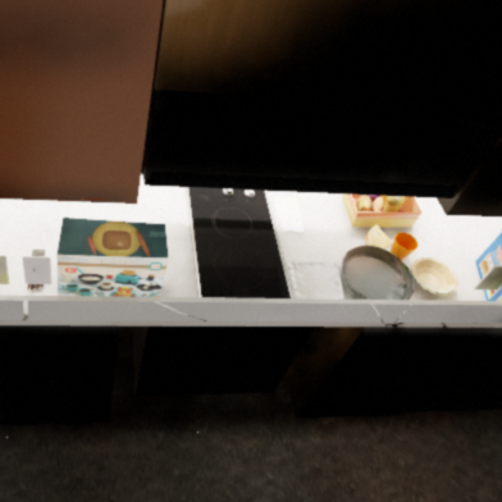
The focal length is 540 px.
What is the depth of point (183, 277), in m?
1.684
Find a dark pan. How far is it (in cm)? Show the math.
Pixel: (365, 269)
Edge pixels: (341, 272), (410, 272)
Size in pixels = 410 - 341 = 69 px
Actual size ≈ 22.6 cm
Distance from the camera = focal length · actual size / size in pixels = 540 · 22.6 / 69 = 176.9 cm
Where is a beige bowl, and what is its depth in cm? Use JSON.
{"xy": [442, 278], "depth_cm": 181.4}
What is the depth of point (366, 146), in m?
1.128
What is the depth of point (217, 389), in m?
2.156
